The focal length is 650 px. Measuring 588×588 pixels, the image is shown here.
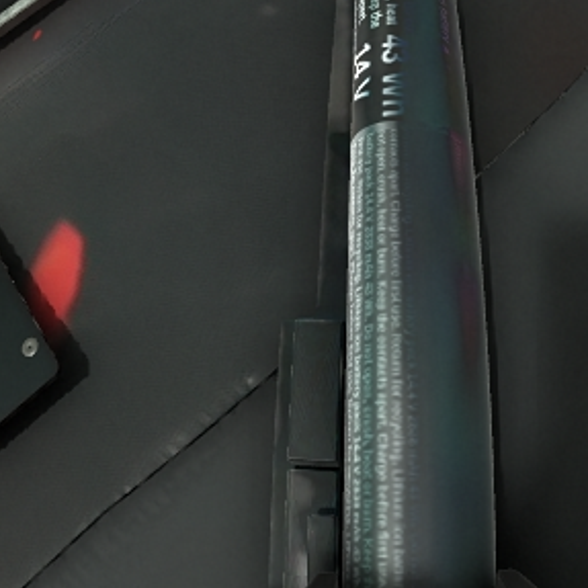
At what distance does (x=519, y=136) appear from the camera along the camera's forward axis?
0.457 feet

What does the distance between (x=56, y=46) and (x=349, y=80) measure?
0.287 feet

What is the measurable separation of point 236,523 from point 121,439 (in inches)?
1.09

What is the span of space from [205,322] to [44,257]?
1.71 inches

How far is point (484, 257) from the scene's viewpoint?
0.431ft

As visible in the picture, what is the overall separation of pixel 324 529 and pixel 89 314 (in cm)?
6.8

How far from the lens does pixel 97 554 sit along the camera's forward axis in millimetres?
119

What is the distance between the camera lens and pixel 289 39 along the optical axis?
0.16 metres

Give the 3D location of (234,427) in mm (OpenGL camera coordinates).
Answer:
(-12, -26, -125)

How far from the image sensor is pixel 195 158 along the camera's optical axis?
14.6cm

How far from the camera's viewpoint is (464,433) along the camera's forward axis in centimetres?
9.6

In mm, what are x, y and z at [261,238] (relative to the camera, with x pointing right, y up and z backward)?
(-7, 12, -136)

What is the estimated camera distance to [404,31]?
0.13 metres

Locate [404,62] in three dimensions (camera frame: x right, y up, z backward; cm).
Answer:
(2.1, 4.6, -12.3)

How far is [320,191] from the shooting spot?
0.14 metres

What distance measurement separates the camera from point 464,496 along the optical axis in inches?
3.63
